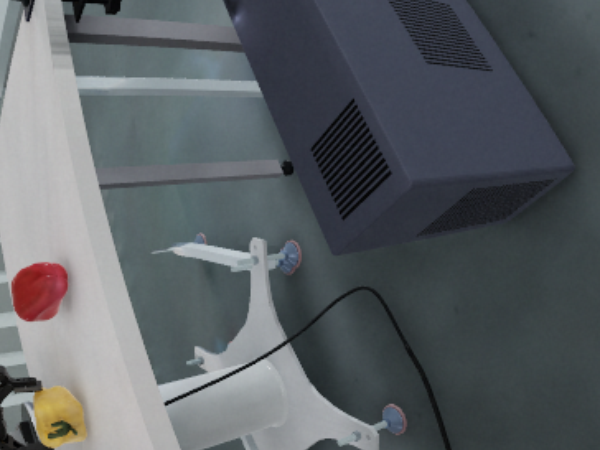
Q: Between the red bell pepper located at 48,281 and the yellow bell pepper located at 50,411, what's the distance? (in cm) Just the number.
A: 17
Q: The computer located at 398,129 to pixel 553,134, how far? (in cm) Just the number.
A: 37
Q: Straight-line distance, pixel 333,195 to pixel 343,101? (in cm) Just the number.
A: 12
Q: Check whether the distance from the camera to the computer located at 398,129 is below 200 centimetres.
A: Yes.
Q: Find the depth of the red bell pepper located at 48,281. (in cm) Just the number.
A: 65
